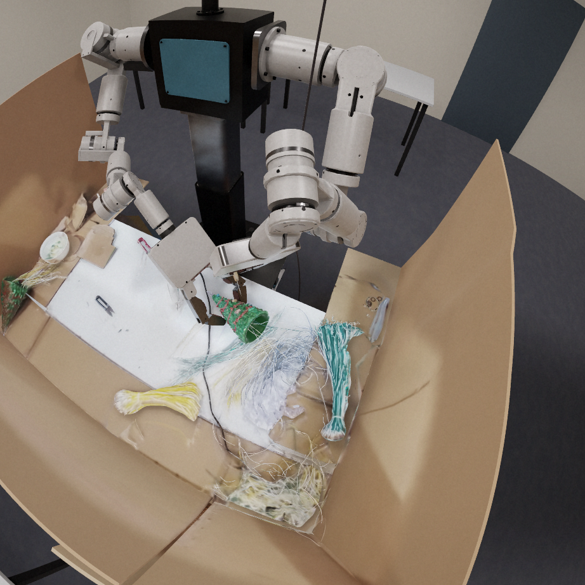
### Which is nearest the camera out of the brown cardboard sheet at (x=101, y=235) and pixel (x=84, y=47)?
Pixel (x=84, y=47)

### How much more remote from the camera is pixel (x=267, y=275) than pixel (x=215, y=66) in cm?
90.1 cm

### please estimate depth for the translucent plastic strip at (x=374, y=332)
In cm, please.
88.6 cm

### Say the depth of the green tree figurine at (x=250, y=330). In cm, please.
82.3 cm

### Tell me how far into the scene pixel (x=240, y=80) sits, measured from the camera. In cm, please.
63.7 cm

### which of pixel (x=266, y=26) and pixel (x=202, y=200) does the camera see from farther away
Pixel (x=202, y=200)

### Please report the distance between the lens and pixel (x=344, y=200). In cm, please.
48.6 cm

